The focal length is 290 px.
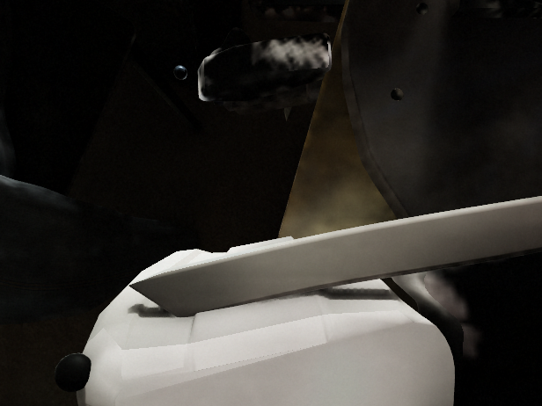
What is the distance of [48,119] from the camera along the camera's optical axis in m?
0.419

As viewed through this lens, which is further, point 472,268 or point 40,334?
point 40,334

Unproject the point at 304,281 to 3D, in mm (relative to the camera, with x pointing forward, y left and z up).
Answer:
(54, -6, -15)

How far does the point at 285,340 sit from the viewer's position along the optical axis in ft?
0.161

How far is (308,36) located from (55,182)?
1.400 ft

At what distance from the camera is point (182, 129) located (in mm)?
901

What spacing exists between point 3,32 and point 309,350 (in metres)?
0.573

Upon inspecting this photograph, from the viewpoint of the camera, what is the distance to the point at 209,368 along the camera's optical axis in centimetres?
4.8

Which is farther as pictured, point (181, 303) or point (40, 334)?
point (40, 334)

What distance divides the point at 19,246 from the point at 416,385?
1.603 feet

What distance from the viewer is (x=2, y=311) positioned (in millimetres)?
391

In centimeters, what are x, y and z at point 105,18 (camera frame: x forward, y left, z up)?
(43.5, 24.1, 26.7)

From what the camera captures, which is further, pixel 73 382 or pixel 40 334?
pixel 40 334

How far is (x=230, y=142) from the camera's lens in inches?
35.32

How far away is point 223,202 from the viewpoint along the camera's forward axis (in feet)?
2.893

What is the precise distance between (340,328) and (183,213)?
0.875m

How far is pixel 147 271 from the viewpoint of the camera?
8.0 centimetres

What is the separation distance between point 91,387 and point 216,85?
0.138 m

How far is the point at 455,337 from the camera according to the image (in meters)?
0.059

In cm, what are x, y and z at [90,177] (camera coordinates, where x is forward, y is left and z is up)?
(89.0, 54.5, 7.6)

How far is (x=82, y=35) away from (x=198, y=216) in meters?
0.533
